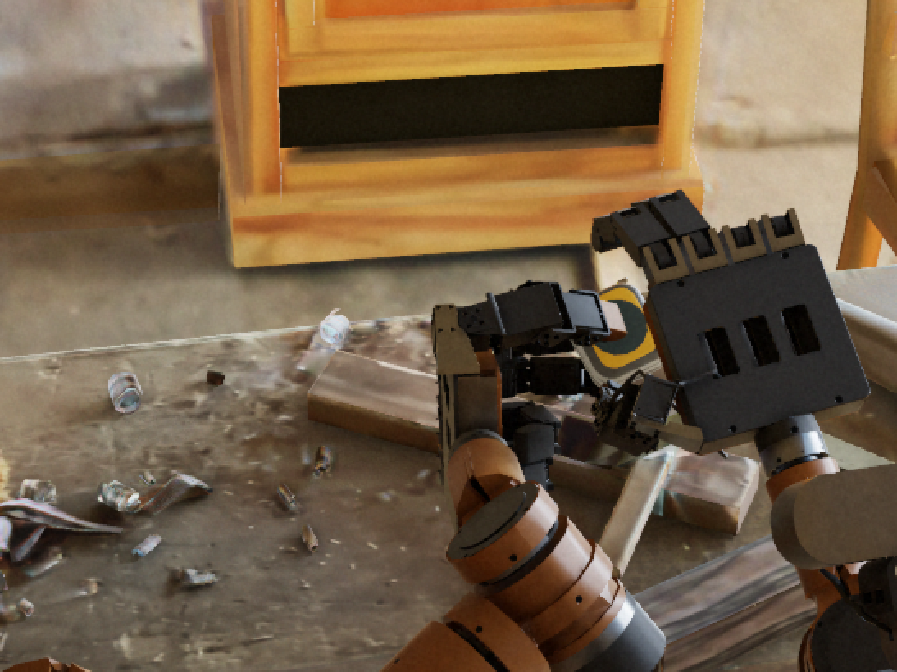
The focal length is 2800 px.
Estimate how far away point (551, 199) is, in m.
3.606
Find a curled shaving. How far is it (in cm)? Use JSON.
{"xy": [115, 495], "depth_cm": 229.2}
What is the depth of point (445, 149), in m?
3.577
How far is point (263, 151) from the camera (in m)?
3.518
